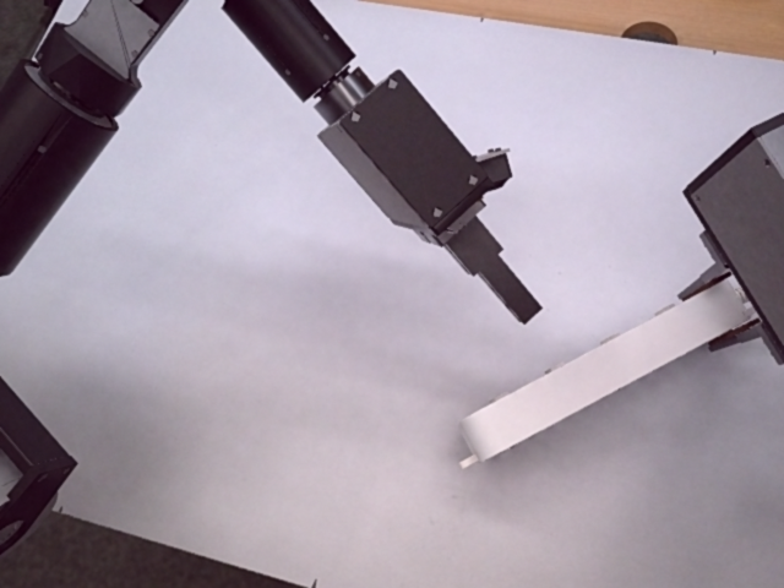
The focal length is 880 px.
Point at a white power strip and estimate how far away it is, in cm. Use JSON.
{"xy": [629, 353], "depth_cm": 56.4}
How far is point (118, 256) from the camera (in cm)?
72.9
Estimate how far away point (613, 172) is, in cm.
70.2
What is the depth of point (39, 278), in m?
0.73
